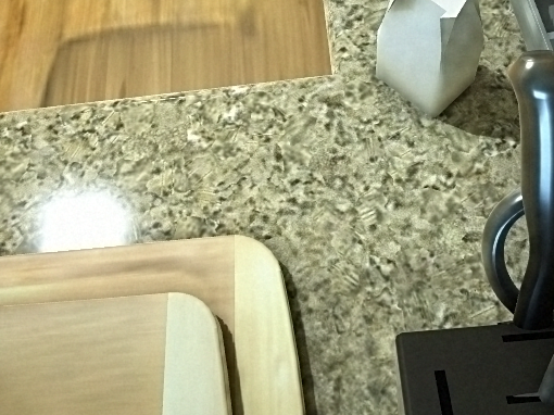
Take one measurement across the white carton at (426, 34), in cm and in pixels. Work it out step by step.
Real size: about 7.5 cm
Edge pixels: (383, 18), (480, 55)
Size in the image = sqrt((480 - 383)^2 + (55 - 18)^2) = 104 px
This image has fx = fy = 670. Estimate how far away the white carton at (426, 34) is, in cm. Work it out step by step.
Depth = focal length * real size / size in the image = 670 * 7.5 / 104 = 48.3 cm
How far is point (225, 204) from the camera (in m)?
0.474
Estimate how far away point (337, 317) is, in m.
0.434
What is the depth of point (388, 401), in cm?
40.8
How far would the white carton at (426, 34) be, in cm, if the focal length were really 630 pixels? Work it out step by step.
Depth = focal length * real size / size in the image = 630 * 7.5 / 104 = 45.4 cm
